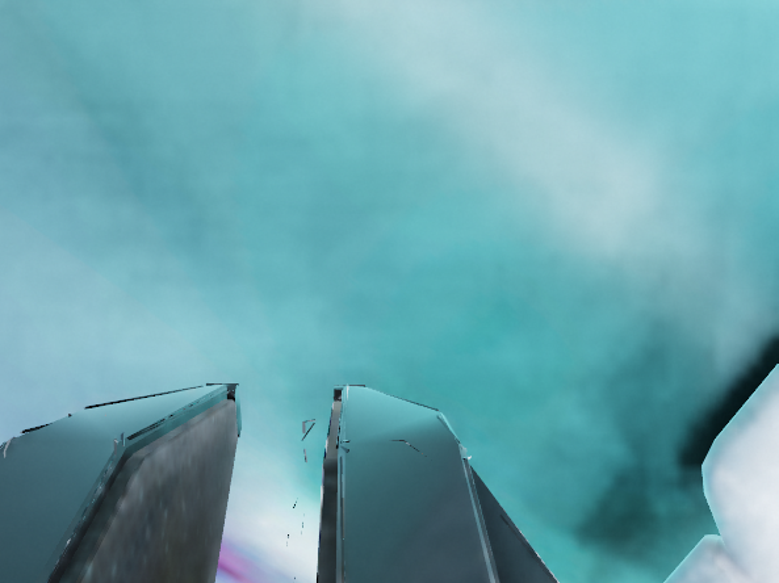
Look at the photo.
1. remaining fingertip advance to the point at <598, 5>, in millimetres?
25 millimetres.
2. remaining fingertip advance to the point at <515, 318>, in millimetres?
24 millimetres.
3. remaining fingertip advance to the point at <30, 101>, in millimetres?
21 millimetres.
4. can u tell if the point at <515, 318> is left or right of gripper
Right.
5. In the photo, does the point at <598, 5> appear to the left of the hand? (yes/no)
No.
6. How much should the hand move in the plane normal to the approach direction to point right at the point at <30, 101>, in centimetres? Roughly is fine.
Left: 3 centimetres, up: 3 centimetres.
